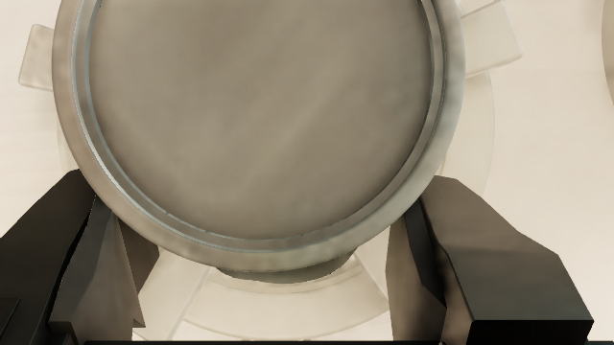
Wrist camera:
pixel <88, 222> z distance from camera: 9 centimetres
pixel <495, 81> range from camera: 18 centimetres
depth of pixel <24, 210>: 18 centimetres
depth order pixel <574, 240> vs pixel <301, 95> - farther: pixel <574, 240>
